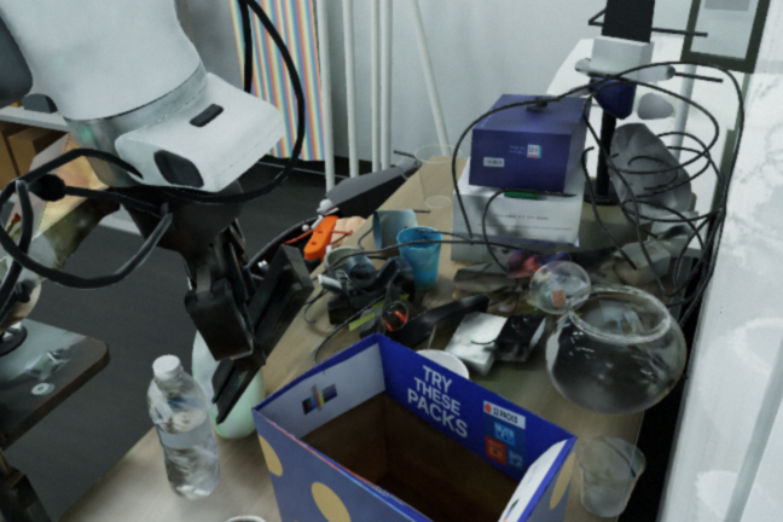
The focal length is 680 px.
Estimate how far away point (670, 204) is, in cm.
123.6
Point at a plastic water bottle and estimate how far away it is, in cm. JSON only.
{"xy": [198, 442], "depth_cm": 80.1}
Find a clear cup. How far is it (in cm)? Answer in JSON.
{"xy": [608, 470], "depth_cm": 80.9}
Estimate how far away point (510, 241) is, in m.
1.21
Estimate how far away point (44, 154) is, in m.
0.48
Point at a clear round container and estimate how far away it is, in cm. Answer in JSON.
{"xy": [642, 369], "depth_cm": 84.6}
